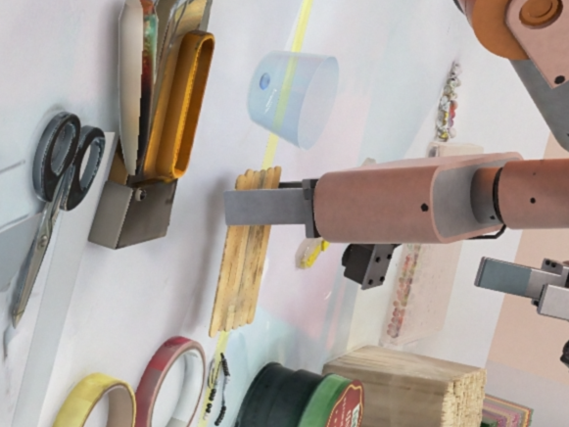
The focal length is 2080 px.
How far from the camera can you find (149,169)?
1.267 m

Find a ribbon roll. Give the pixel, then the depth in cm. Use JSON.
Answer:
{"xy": [338, 402], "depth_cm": 155.0}

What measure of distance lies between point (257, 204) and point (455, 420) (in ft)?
1.402

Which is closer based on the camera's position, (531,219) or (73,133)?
(73,133)

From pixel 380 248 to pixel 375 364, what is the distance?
0.399 m

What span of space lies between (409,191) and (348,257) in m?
0.114

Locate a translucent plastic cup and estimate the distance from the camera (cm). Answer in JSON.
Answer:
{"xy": [294, 101], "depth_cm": 138.3}

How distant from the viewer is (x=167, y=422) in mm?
1442

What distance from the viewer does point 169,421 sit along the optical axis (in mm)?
1443

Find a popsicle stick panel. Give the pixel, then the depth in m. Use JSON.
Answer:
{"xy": [233, 299], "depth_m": 1.408}

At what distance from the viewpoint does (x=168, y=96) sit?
1264 millimetres

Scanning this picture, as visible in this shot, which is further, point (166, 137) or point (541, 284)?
point (541, 284)

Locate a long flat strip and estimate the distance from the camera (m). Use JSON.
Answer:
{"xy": [51, 319], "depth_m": 1.228}

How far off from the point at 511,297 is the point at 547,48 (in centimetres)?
241.6

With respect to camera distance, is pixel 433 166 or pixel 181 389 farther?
pixel 181 389

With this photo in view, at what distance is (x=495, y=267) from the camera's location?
155.5 cm

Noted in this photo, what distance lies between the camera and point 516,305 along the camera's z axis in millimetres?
3331

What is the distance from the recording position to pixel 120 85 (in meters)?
1.209

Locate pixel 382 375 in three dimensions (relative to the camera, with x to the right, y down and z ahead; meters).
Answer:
(0.080, 0.132, 1.702)

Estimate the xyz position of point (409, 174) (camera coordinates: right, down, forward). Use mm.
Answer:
(76, -23, 1264)

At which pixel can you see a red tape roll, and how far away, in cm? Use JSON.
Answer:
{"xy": [141, 423], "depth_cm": 137.7}

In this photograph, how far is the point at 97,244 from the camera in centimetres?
124.3

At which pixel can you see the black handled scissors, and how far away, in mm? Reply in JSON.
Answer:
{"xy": [65, 185], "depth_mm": 1186}
